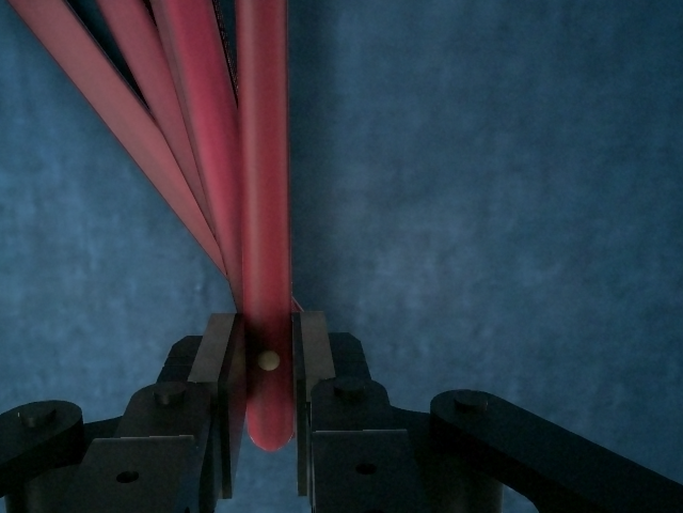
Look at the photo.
What's the depth to the spot at [421, 442]?

Maybe 10.9 centimetres.

Estimate depth: the paper fan at [232, 124].

Around 14.5 centimetres.

Find which of the spot at [623, 196] and the spot at [249, 248] lies farther from the camera.

That's the spot at [623, 196].

Figure out whether the spot at [335, 263] or the spot at [18, 422] is nearer the camera.

The spot at [18, 422] is nearer.

What's the z-distance of the spot at [451, 328] from the camera?

The depth is 18.9 centimetres.

dist the paper fan at [232, 124] to the spot at [18, 422]?

About 6.9 centimetres apart.

